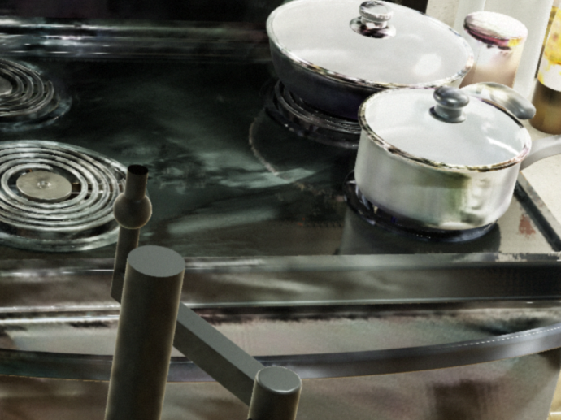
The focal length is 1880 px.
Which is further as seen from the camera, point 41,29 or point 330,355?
point 41,29

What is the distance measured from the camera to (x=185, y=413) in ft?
6.730

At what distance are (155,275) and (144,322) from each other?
33 mm

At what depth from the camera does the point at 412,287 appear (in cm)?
204.6

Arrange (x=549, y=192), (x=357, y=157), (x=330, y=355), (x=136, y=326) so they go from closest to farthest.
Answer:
(x=136, y=326) → (x=330, y=355) → (x=357, y=157) → (x=549, y=192)

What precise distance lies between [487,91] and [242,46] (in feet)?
1.286

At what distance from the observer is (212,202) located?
2.107m

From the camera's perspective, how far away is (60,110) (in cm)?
223.4

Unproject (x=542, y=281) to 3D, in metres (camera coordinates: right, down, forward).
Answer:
(0.291, 0.079, 2.091)

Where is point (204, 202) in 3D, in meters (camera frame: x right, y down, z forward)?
(-0.085, -0.008, 2.104)

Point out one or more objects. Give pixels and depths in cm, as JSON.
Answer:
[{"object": "grey saucepan", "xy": [376, 172], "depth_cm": 209.9}]

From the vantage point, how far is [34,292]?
1.919 m

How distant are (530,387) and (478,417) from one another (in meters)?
0.070

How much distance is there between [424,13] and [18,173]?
680mm

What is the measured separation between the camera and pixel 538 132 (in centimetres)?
251.5

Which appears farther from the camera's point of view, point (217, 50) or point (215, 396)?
point (217, 50)

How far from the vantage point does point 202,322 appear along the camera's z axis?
4.622ft

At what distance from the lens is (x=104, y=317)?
6.427 ft
